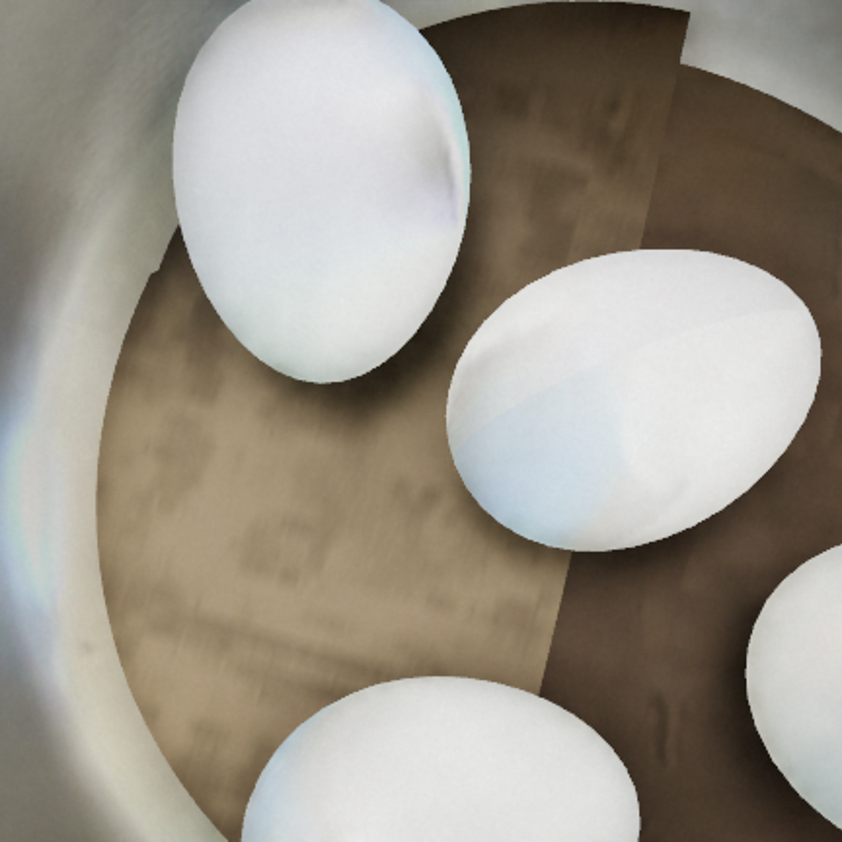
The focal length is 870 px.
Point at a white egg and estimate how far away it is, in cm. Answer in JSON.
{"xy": [671, 384], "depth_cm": 11.5}
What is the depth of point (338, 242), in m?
0.12
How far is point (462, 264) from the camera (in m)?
0.16
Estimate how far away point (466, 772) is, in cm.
11.8
